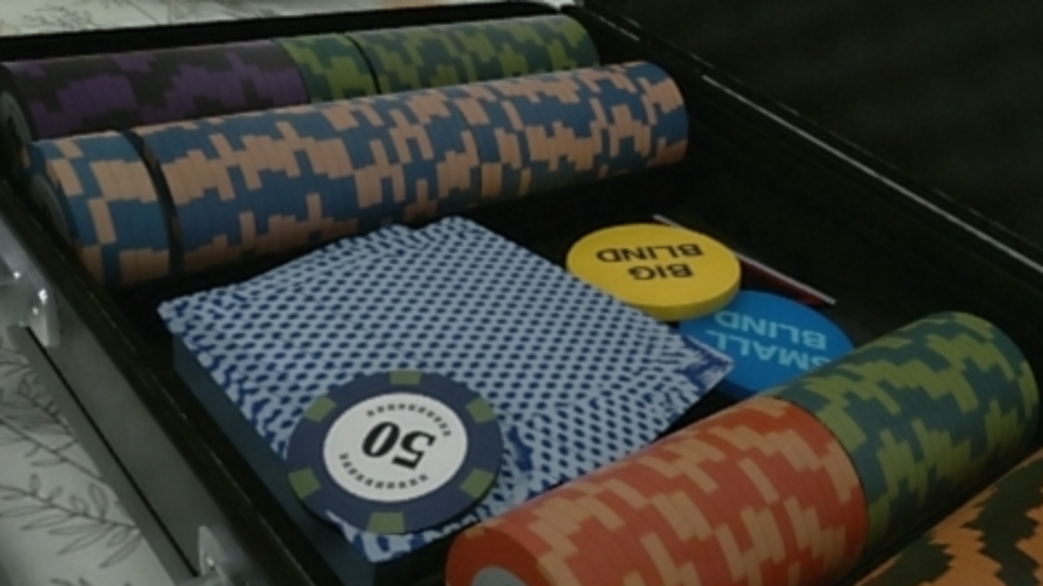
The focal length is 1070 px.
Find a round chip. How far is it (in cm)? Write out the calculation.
Location: (385, 436)
Edges: (286, 456), (503, 449)
Size in pixels = sqrt((503 - 286)^2 + (456 - 449)^2) = 217 px
Actual size ≈ 3.9 cm
Depth = focal length * actual size / size in pixels = 1070 * 3.9 / 217 = 19.2 cm
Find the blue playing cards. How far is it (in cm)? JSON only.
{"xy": [473, 307], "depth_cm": 24.8}
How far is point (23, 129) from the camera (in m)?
0.256
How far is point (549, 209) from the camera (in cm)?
31.0
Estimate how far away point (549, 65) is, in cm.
34.8
